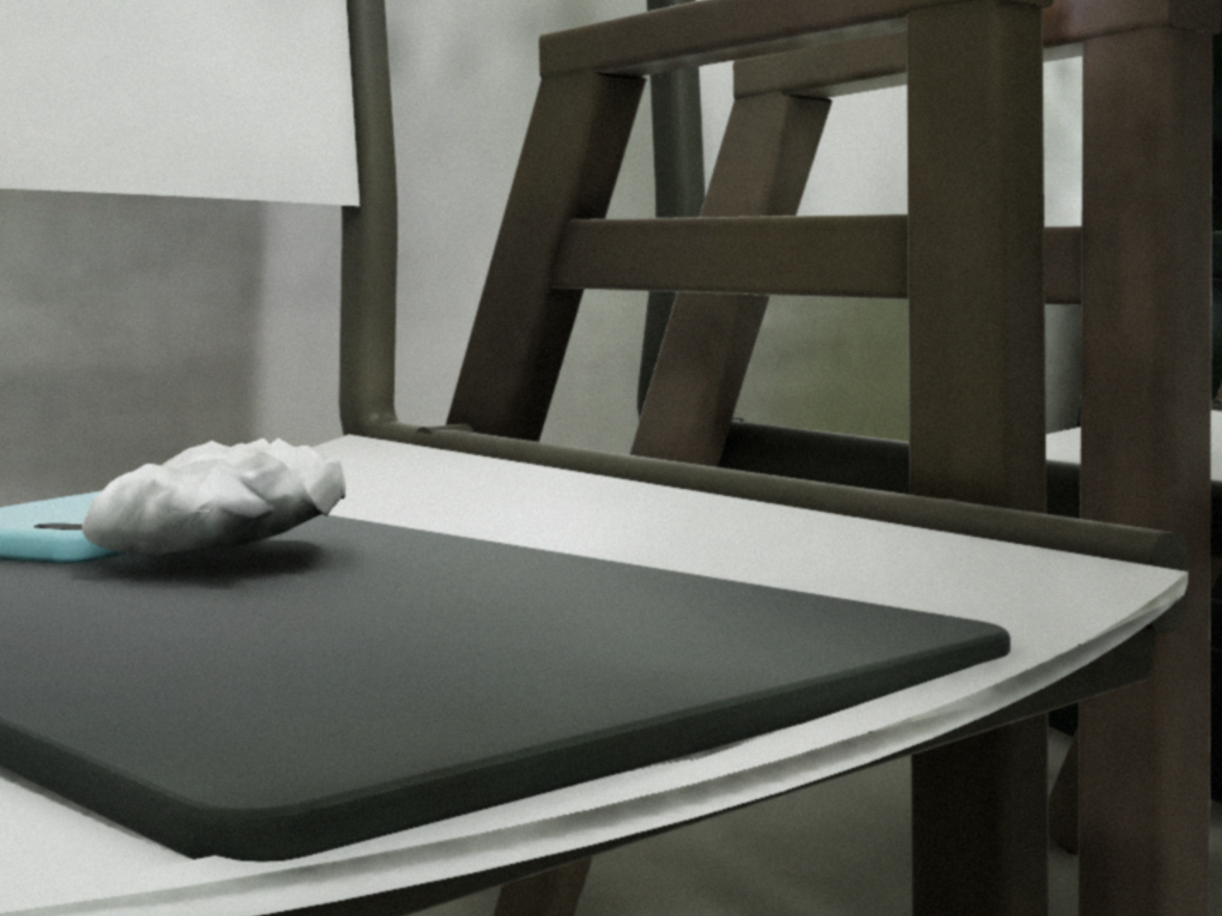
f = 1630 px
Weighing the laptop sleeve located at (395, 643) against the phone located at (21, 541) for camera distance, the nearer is the laptop sleeve.
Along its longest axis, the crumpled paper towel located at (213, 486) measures three inches.
